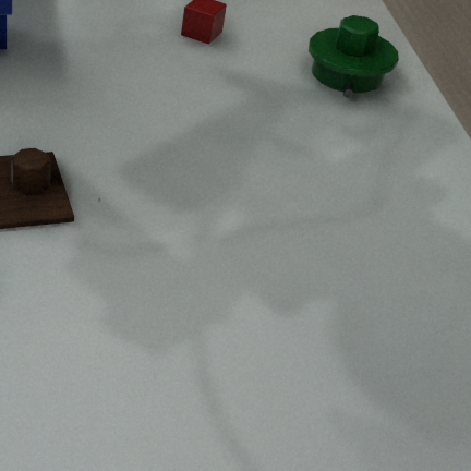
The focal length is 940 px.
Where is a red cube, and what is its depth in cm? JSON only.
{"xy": [194, 23], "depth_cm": 42.9}
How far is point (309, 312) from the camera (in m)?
0.300
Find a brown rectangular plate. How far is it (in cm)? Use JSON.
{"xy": [5, 193], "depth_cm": 33.2}
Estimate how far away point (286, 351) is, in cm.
28.6
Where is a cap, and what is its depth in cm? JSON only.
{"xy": [336, 58], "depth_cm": 40.0}
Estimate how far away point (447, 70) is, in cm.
198.2
